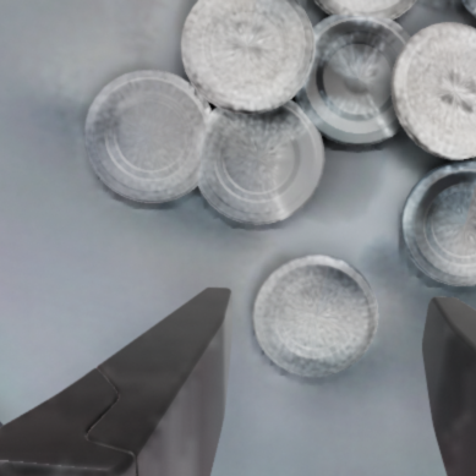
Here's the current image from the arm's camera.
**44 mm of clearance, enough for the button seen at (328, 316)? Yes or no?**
yes

